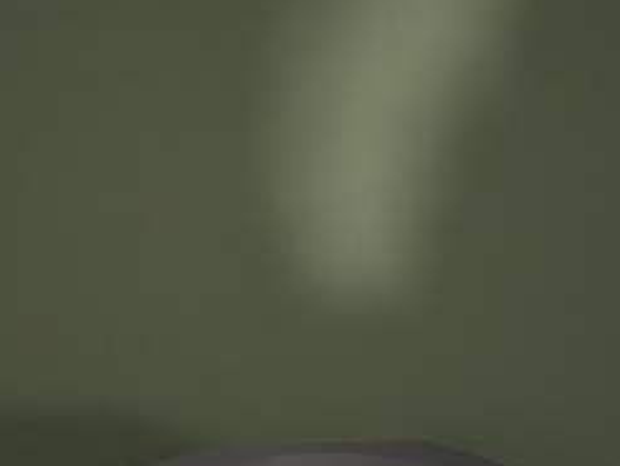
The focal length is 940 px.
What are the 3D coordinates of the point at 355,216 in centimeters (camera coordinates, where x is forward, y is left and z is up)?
(9.3, -0.5, 0.1)

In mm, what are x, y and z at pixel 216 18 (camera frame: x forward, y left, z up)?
(80, 8, 18)

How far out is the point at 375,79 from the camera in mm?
84

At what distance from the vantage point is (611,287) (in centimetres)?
9.9

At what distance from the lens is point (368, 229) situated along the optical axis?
94mm

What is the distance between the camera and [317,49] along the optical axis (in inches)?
3.24

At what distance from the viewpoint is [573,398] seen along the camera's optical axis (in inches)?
4.30

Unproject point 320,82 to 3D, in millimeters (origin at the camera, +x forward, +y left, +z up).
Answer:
(84, -1, 13)

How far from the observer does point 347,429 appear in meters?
0.111

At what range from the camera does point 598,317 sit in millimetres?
102

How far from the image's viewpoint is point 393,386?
0.107m

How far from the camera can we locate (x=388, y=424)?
111 mm
